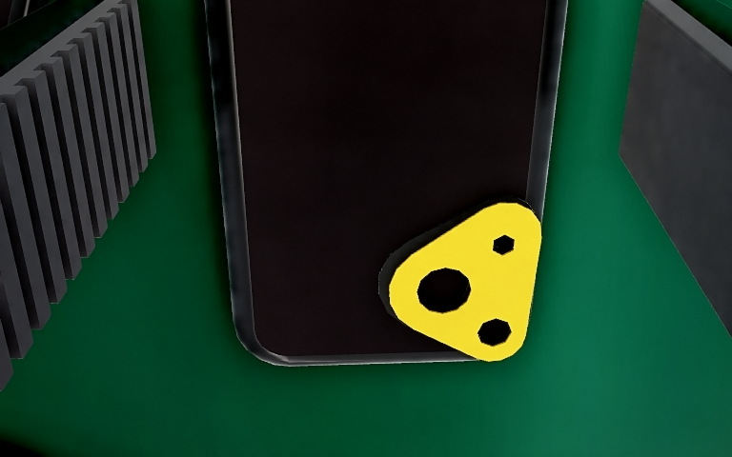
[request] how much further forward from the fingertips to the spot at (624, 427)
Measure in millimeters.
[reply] approx. 13 mm
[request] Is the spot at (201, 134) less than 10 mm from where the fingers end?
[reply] nope
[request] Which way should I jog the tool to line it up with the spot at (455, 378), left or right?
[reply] right
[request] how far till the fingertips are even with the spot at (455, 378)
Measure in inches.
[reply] approx. 0.4 in
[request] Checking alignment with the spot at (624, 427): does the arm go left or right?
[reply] right
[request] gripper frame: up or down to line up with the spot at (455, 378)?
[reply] down
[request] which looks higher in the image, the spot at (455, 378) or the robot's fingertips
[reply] the robot's fingertips
